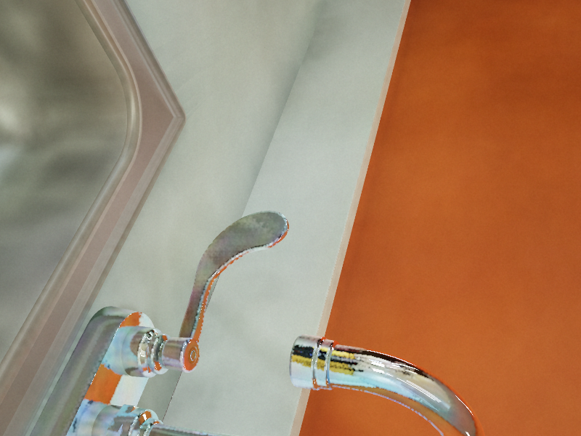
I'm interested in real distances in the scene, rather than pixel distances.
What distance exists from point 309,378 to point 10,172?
29.8cm

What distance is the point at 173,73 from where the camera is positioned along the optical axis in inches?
19.44

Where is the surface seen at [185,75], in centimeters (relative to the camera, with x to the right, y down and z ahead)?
(-8.2, -11.1, 51.0)

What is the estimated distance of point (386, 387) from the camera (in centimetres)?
25.7

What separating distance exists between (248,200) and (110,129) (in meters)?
0.185

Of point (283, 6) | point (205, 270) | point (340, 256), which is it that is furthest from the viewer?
point (283, 6)

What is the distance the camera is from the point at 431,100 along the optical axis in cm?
65.5

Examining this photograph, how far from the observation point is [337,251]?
1.772 feet

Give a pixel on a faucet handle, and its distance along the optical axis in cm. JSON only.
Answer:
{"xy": [258, 224], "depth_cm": 42.5}

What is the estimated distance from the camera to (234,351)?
50.4 cm

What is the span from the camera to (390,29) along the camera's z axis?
728 millimetres

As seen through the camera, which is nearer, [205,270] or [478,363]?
[205,270]

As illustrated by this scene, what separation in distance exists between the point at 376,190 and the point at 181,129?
0.192m

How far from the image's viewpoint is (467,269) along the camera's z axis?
511mm

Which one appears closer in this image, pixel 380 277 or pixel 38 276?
pixel 38 276

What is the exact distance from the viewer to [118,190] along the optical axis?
430mm

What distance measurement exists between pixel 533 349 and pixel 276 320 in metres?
0.188

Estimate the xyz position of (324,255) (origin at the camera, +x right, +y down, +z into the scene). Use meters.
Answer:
(0.028, 0.031, 0.541)
